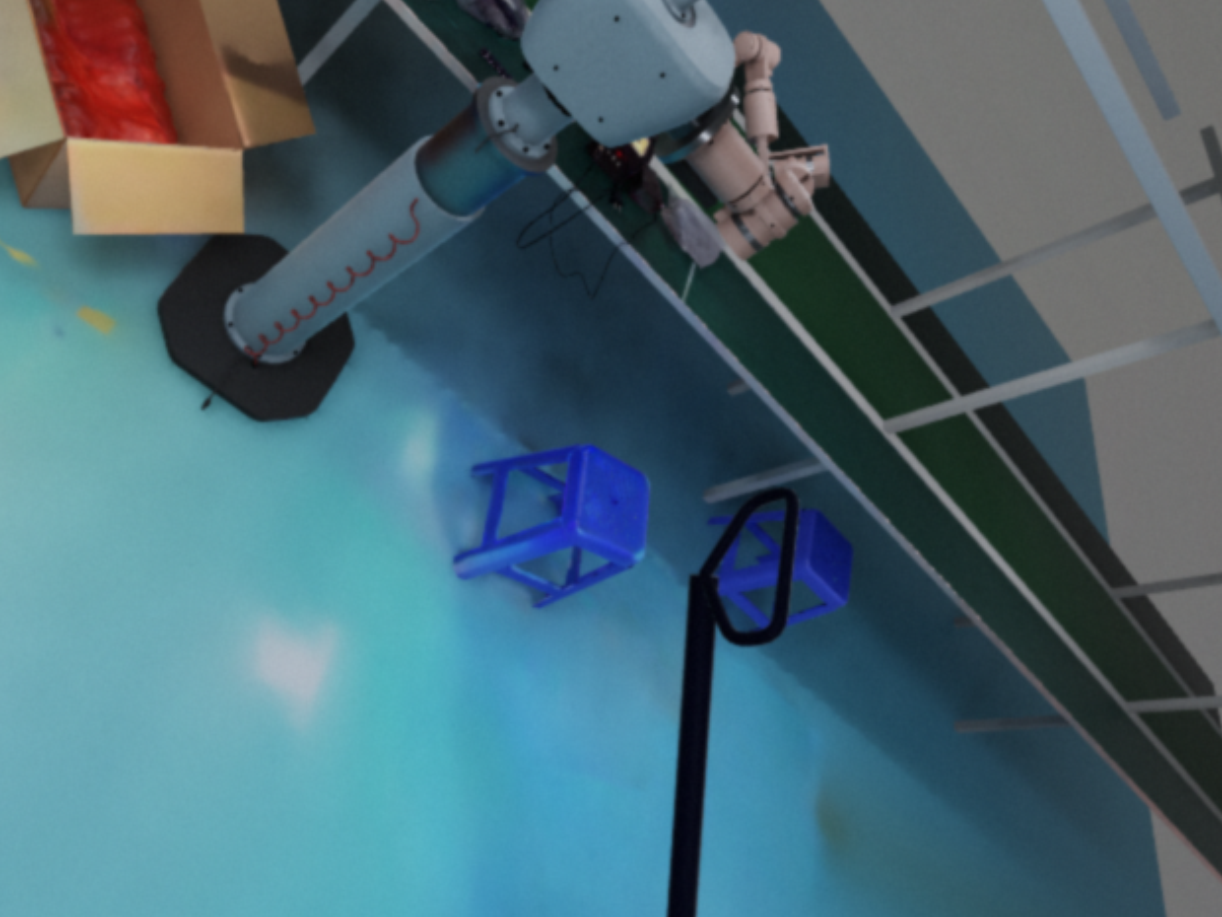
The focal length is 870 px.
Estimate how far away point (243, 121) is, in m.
1.96
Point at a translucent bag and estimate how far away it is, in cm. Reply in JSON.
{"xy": [692, 235], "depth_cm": 224.2}
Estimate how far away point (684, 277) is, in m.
2.23
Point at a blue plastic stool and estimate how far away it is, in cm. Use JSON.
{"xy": [586, 492], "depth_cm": 221.0}
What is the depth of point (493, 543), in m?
2.32
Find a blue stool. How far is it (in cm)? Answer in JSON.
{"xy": [818, 572], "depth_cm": 288.9}
